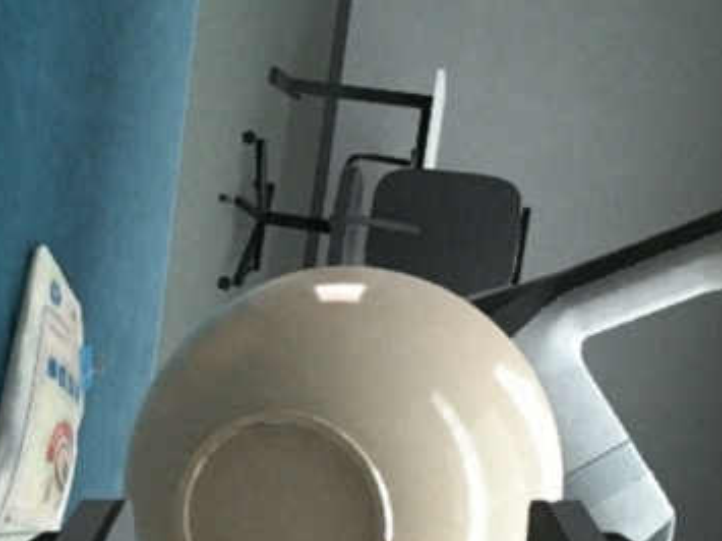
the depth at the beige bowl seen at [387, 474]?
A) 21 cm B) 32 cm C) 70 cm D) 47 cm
A) 21 cm
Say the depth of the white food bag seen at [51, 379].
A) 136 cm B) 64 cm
B) 64 cm
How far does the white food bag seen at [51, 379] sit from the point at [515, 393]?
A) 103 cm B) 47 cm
B) 47 cm
